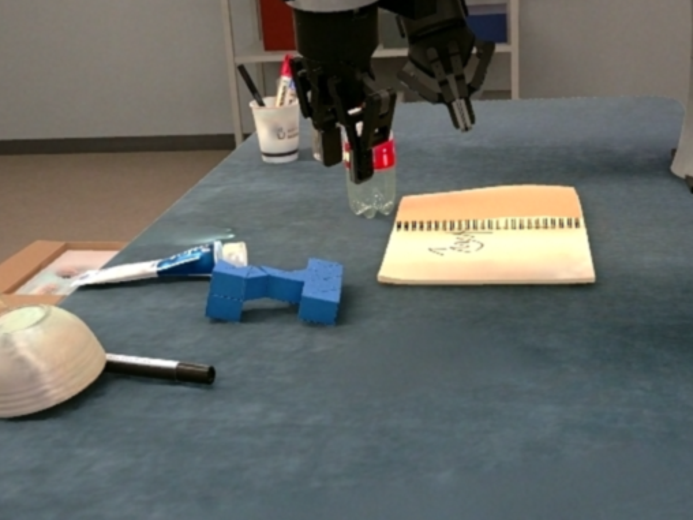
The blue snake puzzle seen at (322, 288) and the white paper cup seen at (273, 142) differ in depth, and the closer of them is the blue snake puzzle.
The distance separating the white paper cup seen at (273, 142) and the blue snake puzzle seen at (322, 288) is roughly 54.9 centimetres.
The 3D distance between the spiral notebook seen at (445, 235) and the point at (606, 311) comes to 23.8 centimetres.
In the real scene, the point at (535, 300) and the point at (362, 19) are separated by 29.7 centimetres, point to point.
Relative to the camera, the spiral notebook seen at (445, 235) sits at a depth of 109.4 centimetres.
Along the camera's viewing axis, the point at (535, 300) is 93.6 centimetres out.
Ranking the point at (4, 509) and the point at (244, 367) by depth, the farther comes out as the point at (244, 367).
